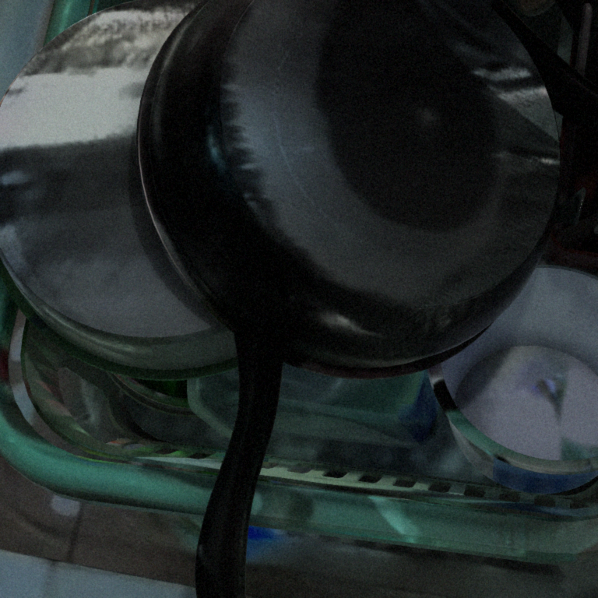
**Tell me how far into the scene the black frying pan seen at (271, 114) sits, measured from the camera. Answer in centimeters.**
Around 83.0 centimetres

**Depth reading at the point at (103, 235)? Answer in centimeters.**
Around 88.3 centimetres

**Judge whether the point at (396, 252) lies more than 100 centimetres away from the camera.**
No

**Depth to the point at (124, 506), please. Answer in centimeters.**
Around 89.4 centimetres

